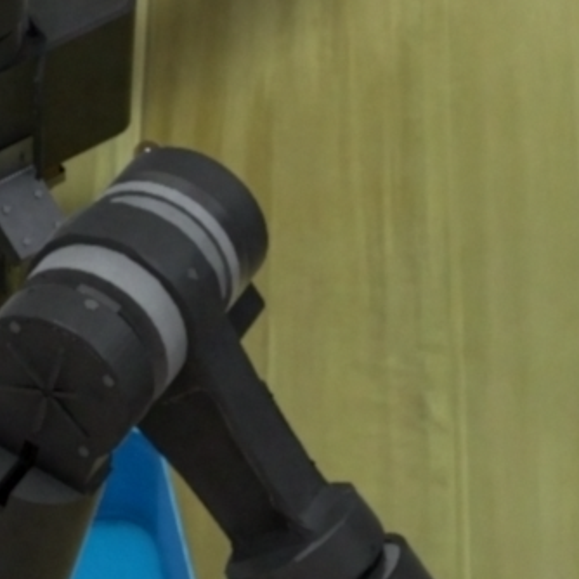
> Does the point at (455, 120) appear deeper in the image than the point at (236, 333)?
Yes.
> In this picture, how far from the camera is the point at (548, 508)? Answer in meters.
1.49
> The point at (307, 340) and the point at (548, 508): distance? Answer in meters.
0.14
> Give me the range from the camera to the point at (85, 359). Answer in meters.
1.08
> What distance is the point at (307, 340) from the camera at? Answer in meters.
1.54
